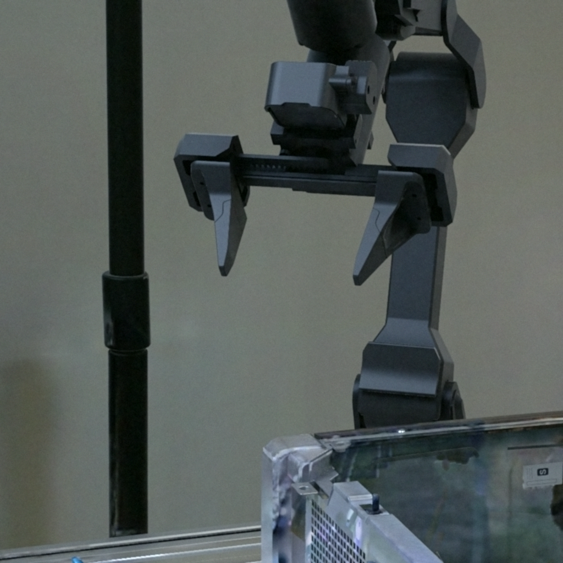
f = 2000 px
<question>Tell me the distance from the camera to pixel 528,519. In feet, please.</question>
<answer>5 feet</answer>
<question>Tell me the distance from the camera to pixel 450,330. In feet, please.</question>
<answer>8 feet</answer>
<question>Tell me the distance from the camera to pixel 105,481. In feet, please.</question>
<answer>8 feet</answer>
